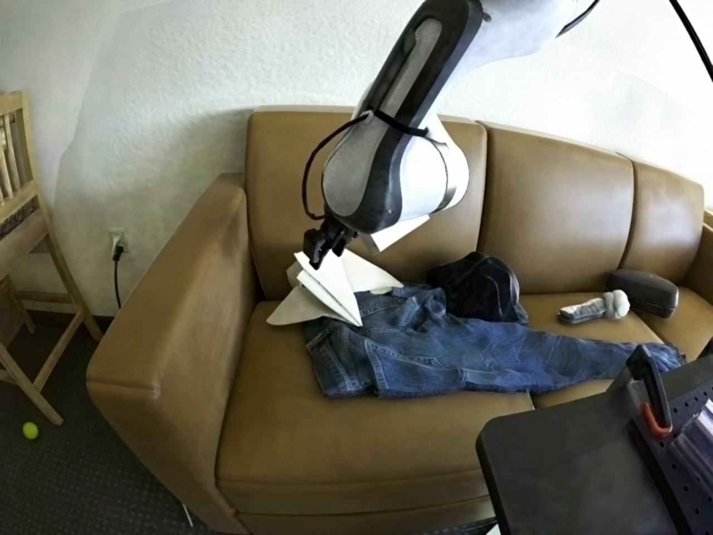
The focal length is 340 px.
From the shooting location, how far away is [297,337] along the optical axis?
2.283 feet

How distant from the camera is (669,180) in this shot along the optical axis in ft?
2.794

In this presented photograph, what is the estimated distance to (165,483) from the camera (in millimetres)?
421

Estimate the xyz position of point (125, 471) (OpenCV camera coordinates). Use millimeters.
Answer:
(-707, 625, 752)

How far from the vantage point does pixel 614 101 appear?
33.57 inches

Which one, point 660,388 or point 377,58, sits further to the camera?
point 377,58

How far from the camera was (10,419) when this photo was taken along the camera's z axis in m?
0.740

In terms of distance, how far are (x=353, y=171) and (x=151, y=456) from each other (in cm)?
44.9

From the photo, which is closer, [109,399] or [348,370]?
[109,399]

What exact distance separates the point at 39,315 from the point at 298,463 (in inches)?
62.70

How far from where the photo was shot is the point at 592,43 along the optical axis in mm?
744

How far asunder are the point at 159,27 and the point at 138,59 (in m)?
0.108

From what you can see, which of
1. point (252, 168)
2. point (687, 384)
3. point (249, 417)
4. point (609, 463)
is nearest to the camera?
point (609, 463)

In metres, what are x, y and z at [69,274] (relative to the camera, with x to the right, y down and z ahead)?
(-1.094, 0.027, 0.990)

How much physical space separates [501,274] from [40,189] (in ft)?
4.707

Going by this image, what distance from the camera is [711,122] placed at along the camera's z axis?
86.2 cm

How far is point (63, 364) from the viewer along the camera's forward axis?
1024 millimetres
